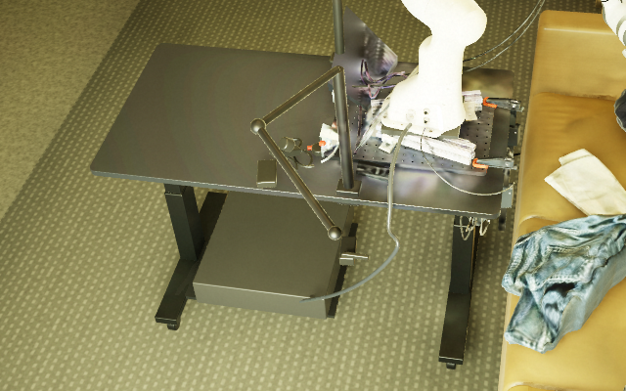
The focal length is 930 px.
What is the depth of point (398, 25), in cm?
412.7
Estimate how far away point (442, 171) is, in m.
2.412
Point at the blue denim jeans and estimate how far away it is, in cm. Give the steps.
Location: (540, 267)
Opposite edges: (501, 286), (620, 282)
Size in the image = sqrt((620 - 501)^2 + (286 - 282)^2) = 119 px
Actual size ≈ 30.4 cm
Depth = focal length * actual size / size in the image = 930 * 30.4 / 119 = 237.6 cm
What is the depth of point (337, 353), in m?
2.886
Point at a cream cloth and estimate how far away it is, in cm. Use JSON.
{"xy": [573, 178], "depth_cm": 273.1}
